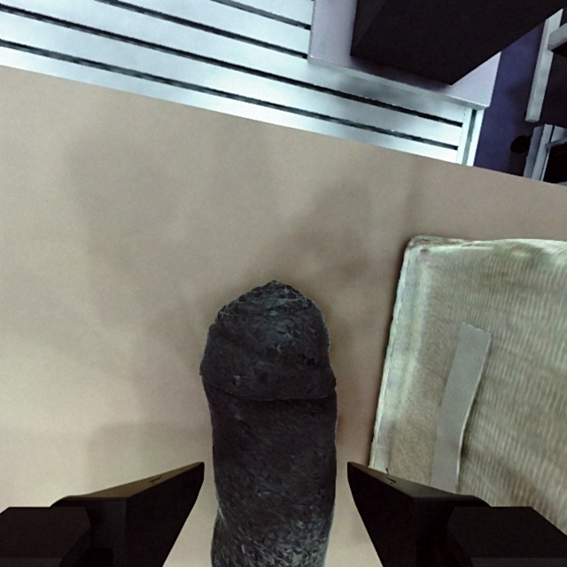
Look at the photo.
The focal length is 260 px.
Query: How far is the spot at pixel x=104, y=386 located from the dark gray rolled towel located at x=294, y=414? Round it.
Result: Looks like 0.14 meters.
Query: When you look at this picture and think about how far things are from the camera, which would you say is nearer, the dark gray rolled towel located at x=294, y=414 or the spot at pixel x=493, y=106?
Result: The dark gray rolled towel located at x=294, y=414 sits closer.
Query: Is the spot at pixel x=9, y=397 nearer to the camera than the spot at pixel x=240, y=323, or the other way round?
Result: The spot at pixel x=240, y=323 is nearer the lens.
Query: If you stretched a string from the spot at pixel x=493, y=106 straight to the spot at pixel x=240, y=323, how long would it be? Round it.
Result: Roughly 1.65 meters in a straight line.
